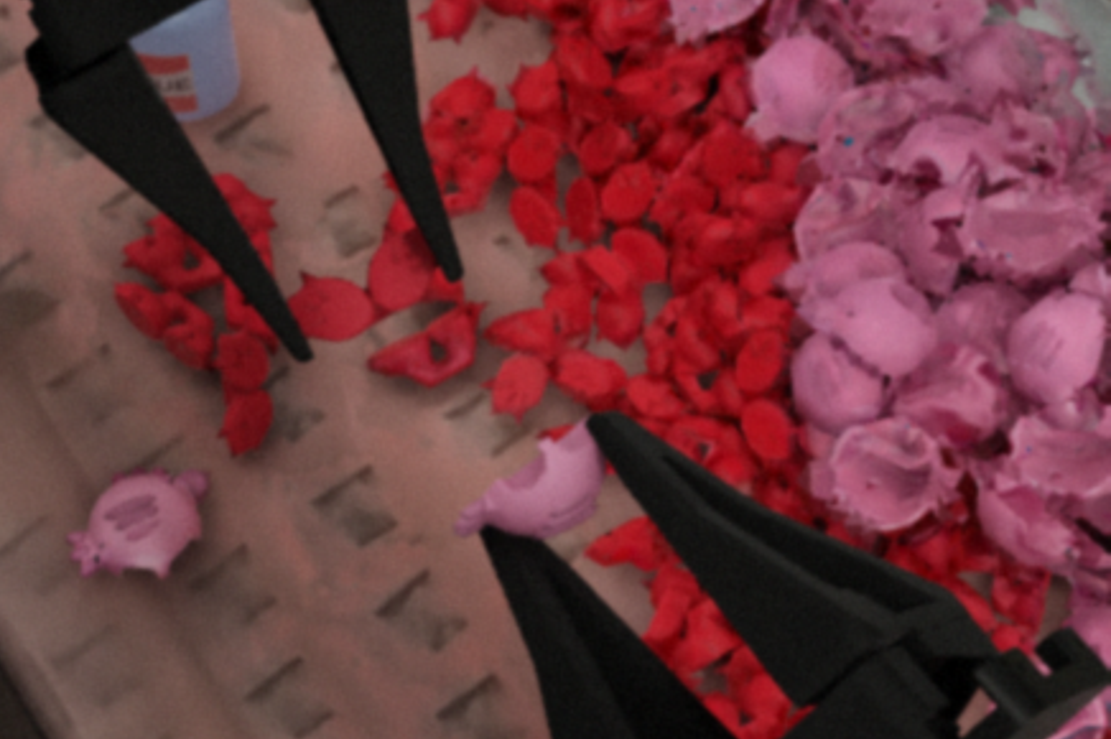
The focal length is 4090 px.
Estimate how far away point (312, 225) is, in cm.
109.5
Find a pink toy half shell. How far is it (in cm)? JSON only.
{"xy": [546, 513], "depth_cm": 79.4}
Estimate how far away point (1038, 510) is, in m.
0.98
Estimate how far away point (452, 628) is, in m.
1.03
